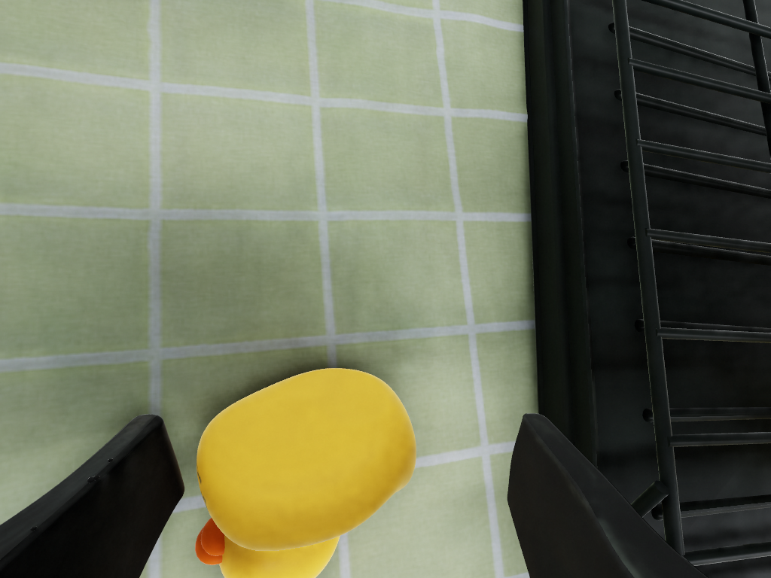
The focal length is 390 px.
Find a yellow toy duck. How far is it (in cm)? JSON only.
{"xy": [290, 482], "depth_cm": 6.9}
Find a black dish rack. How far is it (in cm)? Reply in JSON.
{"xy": [671, 515], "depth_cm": 9.7}
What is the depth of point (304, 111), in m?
0.127
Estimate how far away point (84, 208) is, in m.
0.104
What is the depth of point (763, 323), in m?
0.151
